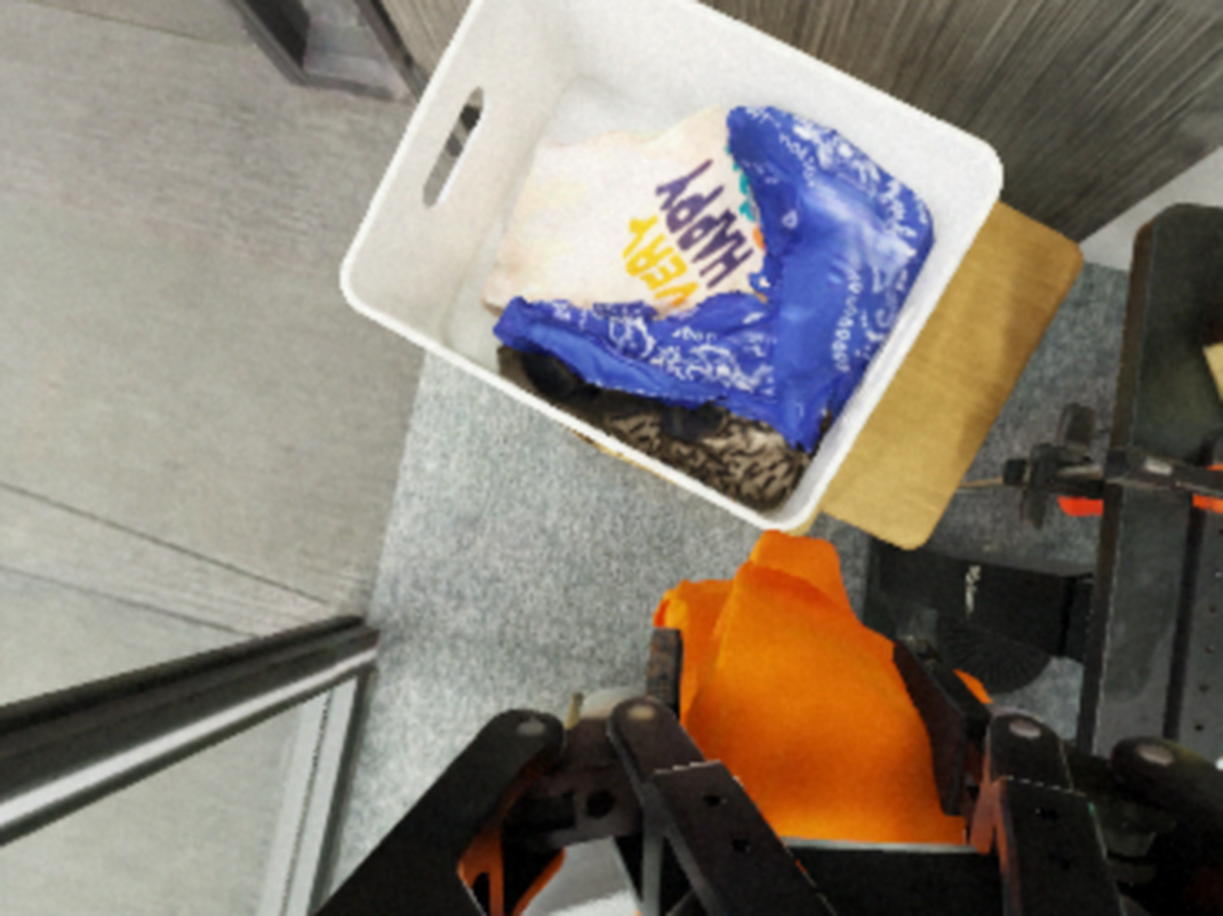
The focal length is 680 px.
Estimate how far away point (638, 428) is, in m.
0.543
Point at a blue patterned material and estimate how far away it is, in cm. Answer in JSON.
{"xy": [844, 254], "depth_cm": 49.9}
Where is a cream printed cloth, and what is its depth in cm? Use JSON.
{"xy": [648, 224], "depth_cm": 51.5}
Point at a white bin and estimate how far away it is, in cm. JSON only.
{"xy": [554, 41], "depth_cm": 56.3}
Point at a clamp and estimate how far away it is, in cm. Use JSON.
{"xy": [1051, 467], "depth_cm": 50.1}
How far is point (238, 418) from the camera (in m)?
1.337
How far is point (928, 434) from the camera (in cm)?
62.3
